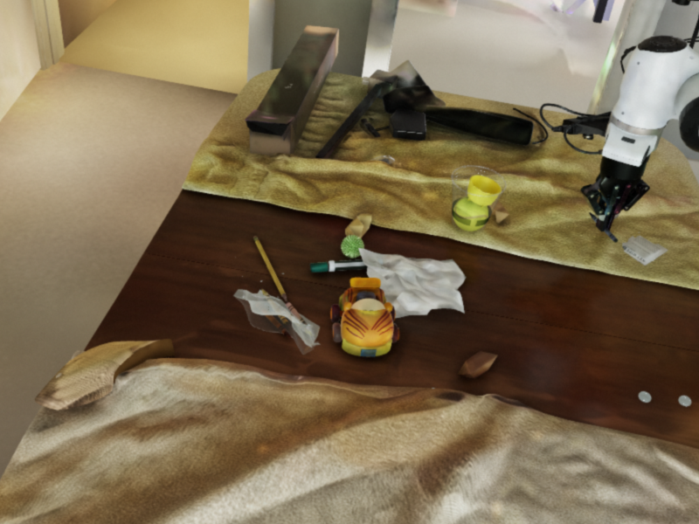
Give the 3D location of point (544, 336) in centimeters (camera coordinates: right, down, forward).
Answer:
(31.1, 11.9, 121.3)

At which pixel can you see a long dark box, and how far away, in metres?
(302,79), 1.657 metres

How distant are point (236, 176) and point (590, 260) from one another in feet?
2.209

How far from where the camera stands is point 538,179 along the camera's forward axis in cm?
155.7

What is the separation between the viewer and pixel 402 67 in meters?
1.774

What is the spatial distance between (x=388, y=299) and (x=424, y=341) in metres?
0.105

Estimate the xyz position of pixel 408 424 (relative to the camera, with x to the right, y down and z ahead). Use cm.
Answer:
(7.8, 21.4, 100.9)

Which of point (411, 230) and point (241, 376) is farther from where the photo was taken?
point (411, 230)

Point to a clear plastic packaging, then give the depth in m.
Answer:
[293, 324], 1.103 m

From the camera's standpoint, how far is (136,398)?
101.5 cm

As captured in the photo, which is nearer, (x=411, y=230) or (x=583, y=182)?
(x=411, y=230)

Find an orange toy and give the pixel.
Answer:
(358,304)

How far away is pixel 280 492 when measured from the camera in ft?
3.035

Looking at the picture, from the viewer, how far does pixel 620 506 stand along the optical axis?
967mm

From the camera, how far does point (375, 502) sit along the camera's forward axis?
937 millimetres

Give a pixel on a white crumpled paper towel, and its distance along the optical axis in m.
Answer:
(435, 280), 1.277 m

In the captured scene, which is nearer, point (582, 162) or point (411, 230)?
point (411, 230)

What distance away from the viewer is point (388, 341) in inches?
44.58

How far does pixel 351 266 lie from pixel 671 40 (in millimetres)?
615

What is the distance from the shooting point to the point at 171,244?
1.300m

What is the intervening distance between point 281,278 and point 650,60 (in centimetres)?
67.0
